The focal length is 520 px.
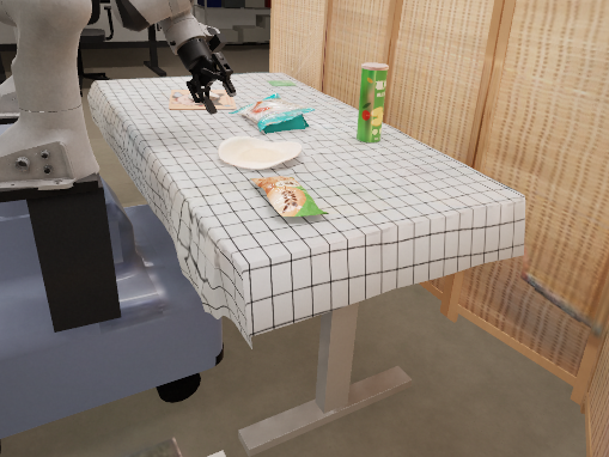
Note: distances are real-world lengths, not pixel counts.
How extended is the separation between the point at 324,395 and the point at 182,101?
3.307ft

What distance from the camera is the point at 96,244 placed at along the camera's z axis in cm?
112.4

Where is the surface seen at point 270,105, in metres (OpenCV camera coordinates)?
(-0.095, -0.350, 1.479)

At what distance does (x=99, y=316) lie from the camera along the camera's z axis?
3.951 ft

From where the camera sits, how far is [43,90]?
0.96m

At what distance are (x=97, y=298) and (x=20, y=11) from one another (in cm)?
60.1

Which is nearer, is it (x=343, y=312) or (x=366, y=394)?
(x=343, y=312)

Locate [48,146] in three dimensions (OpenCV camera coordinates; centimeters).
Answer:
(-48.5, -15.6, 100.1)

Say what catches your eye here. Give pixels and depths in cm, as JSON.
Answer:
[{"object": "green chips can", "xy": [373, 91], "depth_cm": 133.8}, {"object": "white plate", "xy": [254, 158], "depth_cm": 124.1}]

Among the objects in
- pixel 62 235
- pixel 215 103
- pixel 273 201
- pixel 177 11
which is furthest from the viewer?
pixel 215 103

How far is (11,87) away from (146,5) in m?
0.51

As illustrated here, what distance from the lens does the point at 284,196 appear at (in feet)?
3.26

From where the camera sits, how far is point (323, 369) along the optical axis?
55.14 inches

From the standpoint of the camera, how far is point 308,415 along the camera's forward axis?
145.0 centimetres

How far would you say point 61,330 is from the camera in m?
1.18

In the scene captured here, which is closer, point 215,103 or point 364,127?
point 364,127

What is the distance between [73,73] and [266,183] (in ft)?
1.37

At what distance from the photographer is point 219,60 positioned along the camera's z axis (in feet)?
3.99
